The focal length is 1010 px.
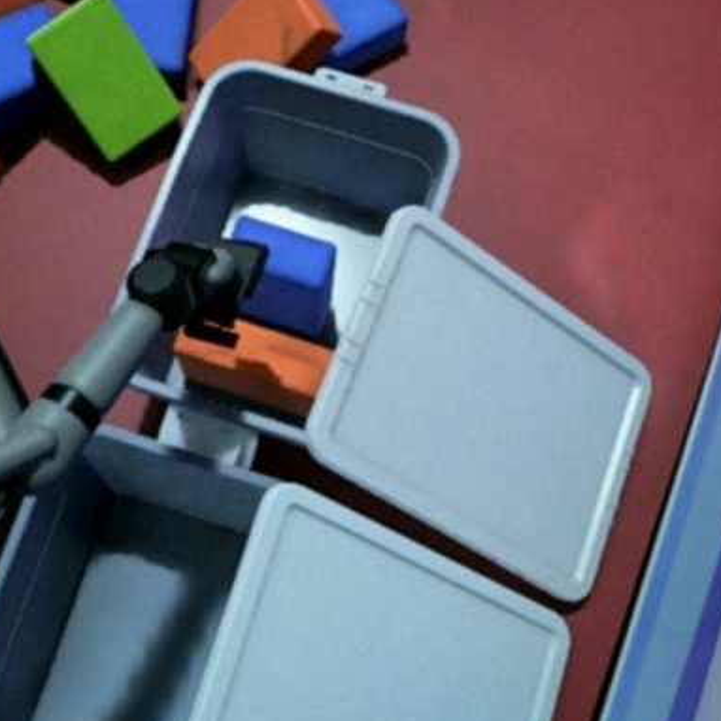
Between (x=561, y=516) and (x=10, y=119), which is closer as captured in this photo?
(x=561, y=516)

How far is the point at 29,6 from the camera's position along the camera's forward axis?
168.1 cm

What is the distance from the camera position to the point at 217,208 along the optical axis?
5.220 ft

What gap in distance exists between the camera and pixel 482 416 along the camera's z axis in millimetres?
1412

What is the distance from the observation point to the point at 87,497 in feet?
4.673

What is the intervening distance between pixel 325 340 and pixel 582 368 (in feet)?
1.288

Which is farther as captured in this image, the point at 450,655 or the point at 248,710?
the point at 450,655

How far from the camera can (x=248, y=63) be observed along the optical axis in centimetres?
143.9

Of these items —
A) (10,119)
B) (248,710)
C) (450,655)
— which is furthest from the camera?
(10,119)

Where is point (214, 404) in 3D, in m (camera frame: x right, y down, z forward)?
(-0.189, 0.057, 1.302)

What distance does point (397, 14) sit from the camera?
1.708 metres

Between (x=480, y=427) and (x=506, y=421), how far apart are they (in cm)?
5.1

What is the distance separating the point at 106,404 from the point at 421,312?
0.508 metres

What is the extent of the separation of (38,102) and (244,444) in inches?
28.63

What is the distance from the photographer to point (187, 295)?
1043mm

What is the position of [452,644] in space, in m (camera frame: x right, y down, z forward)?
(0.122, 0.380, 1.374)

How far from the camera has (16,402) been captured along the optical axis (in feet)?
4.585
